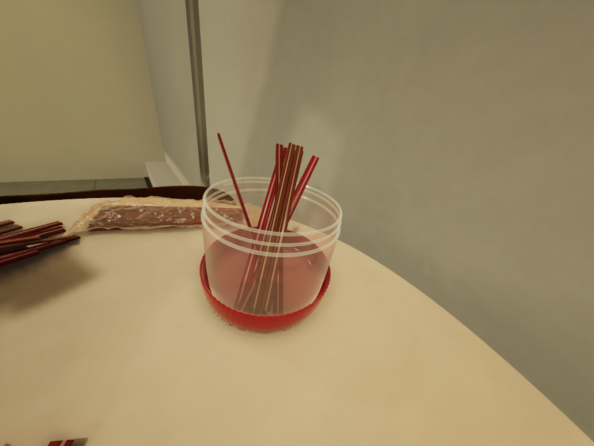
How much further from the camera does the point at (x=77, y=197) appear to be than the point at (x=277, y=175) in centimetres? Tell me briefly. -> Around 21.2 cm deeper.
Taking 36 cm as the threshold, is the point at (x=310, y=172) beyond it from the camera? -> Nope
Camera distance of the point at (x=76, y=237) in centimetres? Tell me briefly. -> About 14.1 cm from the camera.
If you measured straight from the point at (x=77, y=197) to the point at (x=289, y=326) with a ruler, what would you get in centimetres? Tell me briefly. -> Estimated: 50.0 cm.
